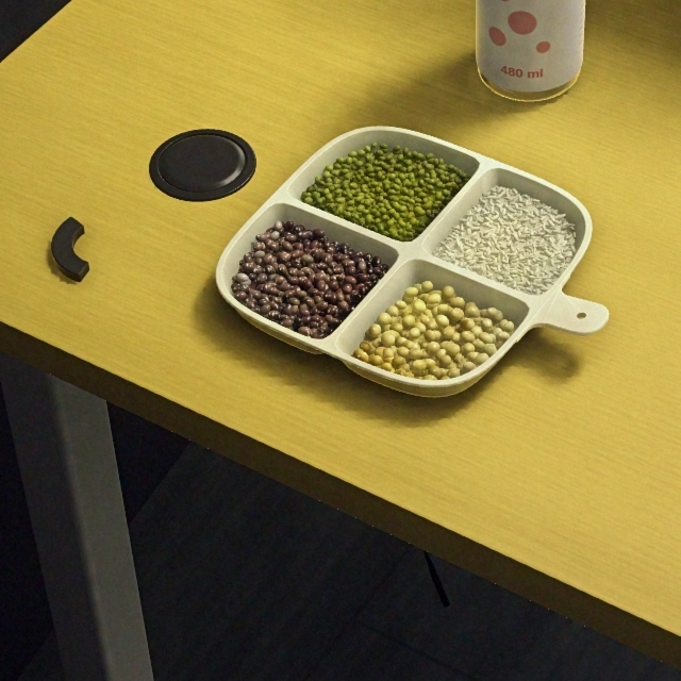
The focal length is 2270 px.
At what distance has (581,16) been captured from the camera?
1226mm

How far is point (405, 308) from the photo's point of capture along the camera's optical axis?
1132 mm

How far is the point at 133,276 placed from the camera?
1169 millimetres

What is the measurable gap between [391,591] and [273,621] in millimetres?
105

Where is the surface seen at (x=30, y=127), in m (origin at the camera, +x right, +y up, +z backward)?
(-0.172, 0.118, -1.255)

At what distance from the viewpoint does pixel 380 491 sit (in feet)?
3.48

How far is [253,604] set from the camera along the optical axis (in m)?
1.96

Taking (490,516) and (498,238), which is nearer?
(490,516)

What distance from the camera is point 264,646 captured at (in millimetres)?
1928

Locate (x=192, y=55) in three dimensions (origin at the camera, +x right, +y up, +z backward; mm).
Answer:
(-85, 162, -1293)

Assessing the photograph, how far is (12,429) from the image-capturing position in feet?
4.44

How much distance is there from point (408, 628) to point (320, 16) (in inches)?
29.96

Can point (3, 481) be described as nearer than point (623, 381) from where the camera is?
No

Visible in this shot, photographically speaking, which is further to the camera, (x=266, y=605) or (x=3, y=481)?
(x=266, y=605)

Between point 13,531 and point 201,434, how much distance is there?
0.73 m

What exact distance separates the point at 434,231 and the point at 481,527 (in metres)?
0.18

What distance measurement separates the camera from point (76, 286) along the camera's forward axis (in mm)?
1165
